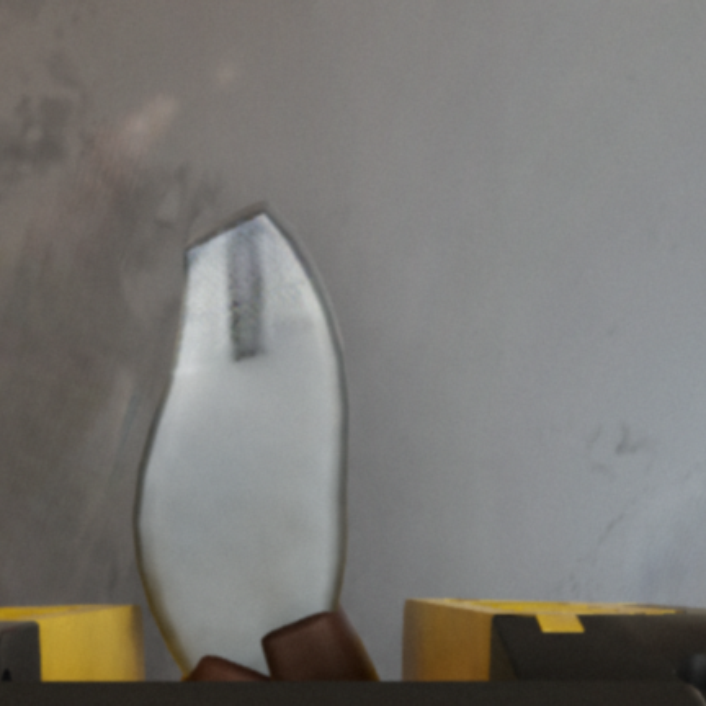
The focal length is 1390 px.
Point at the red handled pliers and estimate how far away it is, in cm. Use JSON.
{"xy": [257, 585], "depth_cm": 16.5}
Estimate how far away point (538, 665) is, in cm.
11.1
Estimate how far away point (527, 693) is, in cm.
9.7
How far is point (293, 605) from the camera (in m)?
0.17
